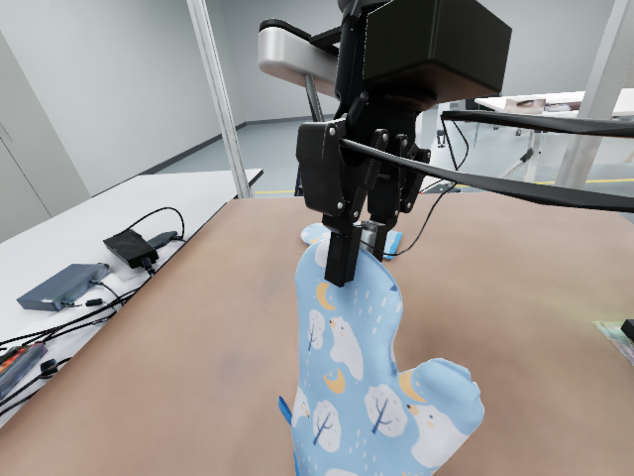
**Range to pixel column 425, row 401?
A: 19.2 centimetres
B: 11.3 centimetres**
A: 19.2 centimetres

**From where the camera stands, is pixel column 305, row 322 or the big adapter near column 134, row 253 closer?
A: pixel column 305, row 322
B: the big adapter near column 134, row 253**
A: pixel column 305, row 322

**What's the distance between the flat rectangular box near column 69, row 277 and the blue oven mitt near column 343, row 388?
A: 81.6 centimetres
B: 43.3 centimetres**
A: 81.6 centimetres

**What's the depth of the flat rectangular box near column 69, row 277 in this frame?
A: 40.8 centimetres
B: 132.9 centimetres
C: 73.6 centimetres**
C: 73.6 centimetres

**How much more depth does pixel column 424, row 294 have than pixel column 465, row 97?
A: 19.3 centimetres
B: 37.9 centimetres
C: 9.9 centimetres**
B: 37.9 centimetres

**Find the depth of the blue oven mitt near column 343, row 388.
A: 6.8 centimetres
B: 25.4 centimetres
C: 3.5 centimetres
D: 13.1 centimetres**
B: 25.4 centimetres

**How far away from the viewer does pixel column 514, row 416 sit?
A: 37.3 centimetres
B: 13.2 centimetres
C: 22.2 centimetres
D: 62.6 centimetres**
A: 37.3 centimetres

